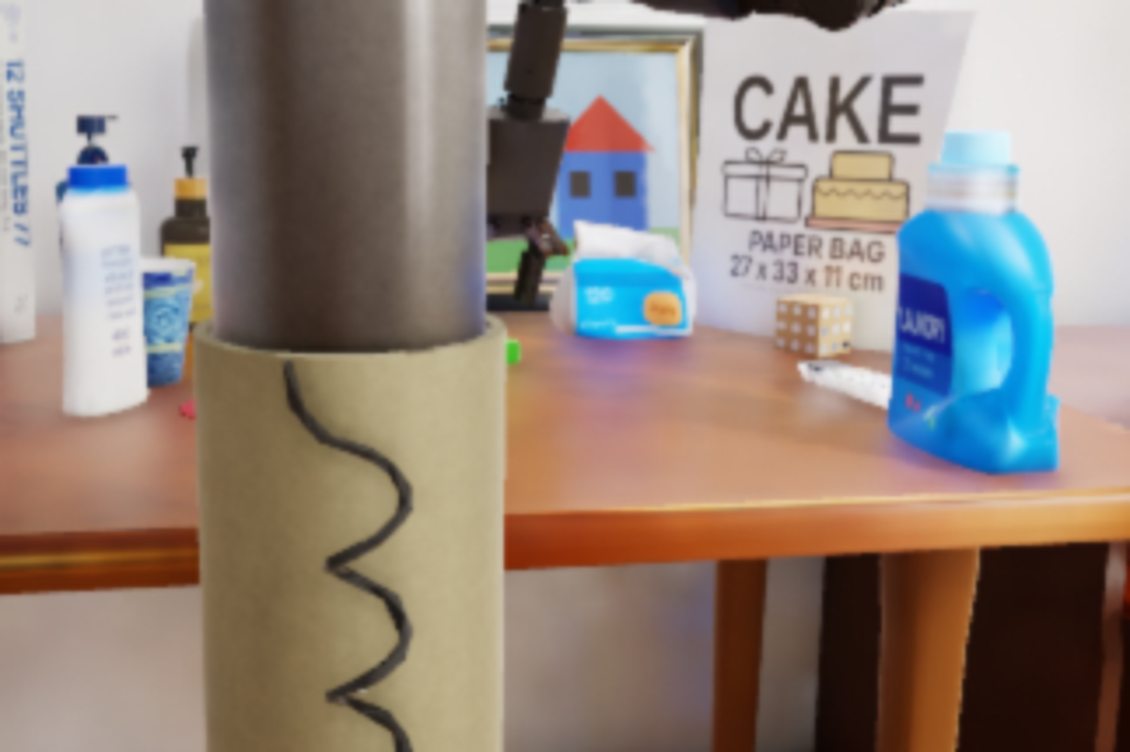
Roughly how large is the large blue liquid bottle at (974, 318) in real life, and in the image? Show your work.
Real size: about 21.9 cm
Opposite edges: (974, 165), (974, 472)
Apparent size = 472 - 165 = 307 px
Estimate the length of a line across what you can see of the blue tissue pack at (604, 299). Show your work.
Real size: about 15.6 cm
Opposite edges: (553, 299), (695, 299)
Apparent size = 695 - 553 = 142 px
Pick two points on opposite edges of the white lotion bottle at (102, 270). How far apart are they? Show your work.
Real size: about 20.3 cm
Opposite edges: (100, 164), (105, 412)
Apparent size = sqrt((105 - 100)^2 + (412 - 164)^2) = 248 px
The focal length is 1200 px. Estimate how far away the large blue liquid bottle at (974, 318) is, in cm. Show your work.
Depth = focal length * real size / apparent size = 1200 * 21.9 / 307 = 85.6 cm
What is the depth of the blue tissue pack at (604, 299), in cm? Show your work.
Depth = focal length * real size / apparent size = 1200 * 15.6 / 142 = 131.8 cm
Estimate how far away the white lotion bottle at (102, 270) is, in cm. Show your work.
Depth = focal length * real size / apparent size = 1200 * 20.3 / 248 = 98.2 cm
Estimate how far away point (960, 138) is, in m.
0.874
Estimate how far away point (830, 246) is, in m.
1.277
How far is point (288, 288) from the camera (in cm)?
53.9
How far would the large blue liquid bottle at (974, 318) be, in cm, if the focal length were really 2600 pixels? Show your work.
Depth = focal length * real size / apparent size = 2600 * 21.9 / 307 = 185.5 cm
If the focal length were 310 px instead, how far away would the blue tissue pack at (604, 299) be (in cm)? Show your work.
Depth = focal length * real size / apparent size = 310 * 15.6 / 142 = 34.1 cm
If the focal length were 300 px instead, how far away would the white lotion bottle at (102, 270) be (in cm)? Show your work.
Depth = focal length * real size / apparent size = 300 * 20.3 / 248 = 24.6 cm
